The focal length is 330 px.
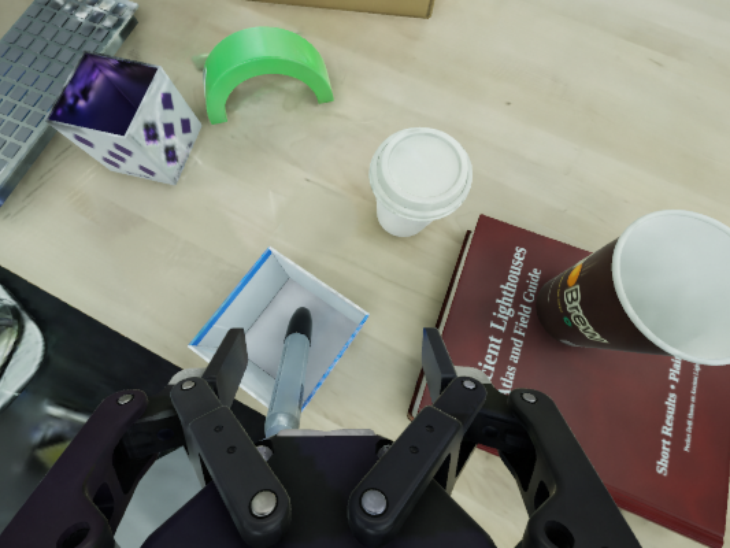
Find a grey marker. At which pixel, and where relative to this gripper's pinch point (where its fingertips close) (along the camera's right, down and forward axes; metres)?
(289, 374), offset (-0.036, 0.038, 0.047)

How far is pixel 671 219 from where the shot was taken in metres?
0.215

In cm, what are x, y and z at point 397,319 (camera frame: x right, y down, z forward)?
(3.1, 4.5, 32.9)

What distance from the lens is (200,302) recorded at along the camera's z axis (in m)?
0.324

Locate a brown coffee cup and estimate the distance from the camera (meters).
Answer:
(658, 280), 0.256 meters

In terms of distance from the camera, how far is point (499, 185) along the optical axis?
0.371 m

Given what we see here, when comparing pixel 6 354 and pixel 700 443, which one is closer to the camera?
pixel 700 443

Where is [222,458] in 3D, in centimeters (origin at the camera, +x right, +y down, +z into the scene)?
(-3.7, 4.8, 8.5)

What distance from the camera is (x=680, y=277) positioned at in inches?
9.53

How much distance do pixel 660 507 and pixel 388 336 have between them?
24.1 cm

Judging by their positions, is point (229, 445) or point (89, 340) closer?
point (229, 445)

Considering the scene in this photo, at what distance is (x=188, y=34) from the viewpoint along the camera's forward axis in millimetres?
402

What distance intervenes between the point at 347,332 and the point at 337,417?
3.05 inches

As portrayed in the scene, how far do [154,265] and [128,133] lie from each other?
4.90 inches

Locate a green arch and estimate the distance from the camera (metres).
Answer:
(233, 55), 0.317 metres

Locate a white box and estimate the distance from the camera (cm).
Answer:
(103,113), 32.8 cm

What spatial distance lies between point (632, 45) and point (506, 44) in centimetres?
15.4

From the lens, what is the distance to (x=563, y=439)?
10.0 centimetres

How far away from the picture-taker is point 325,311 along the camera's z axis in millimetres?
325

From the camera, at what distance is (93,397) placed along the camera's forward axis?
1088 millimetres

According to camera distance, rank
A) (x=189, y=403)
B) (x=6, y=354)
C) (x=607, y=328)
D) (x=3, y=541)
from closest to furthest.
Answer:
(x=3, y=541)
(x=189, y=403)
(x=607, y=328)
(x=6, y=354)
